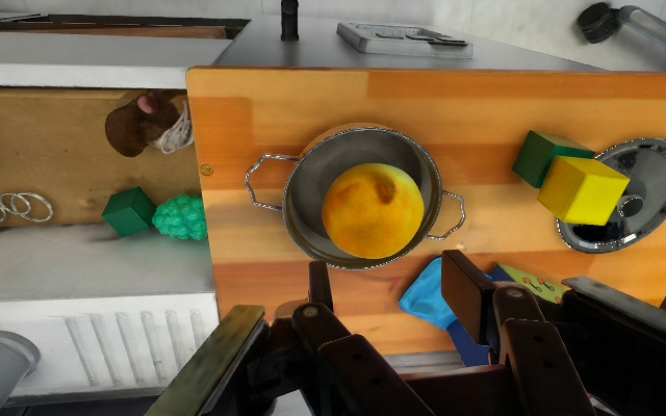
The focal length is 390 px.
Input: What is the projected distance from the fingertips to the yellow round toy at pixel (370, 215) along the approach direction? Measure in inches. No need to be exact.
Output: 2 in
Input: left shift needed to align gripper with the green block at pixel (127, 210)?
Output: yes
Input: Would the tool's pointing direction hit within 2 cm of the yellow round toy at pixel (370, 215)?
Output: yes
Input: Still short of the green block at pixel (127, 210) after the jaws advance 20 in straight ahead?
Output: no
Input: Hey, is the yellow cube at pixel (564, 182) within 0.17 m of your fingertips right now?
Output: yes
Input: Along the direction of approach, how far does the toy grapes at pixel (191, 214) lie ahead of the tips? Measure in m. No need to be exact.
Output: 0.18 m
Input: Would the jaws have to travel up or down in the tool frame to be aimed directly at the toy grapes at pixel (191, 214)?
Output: down
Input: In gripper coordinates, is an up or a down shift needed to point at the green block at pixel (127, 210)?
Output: down
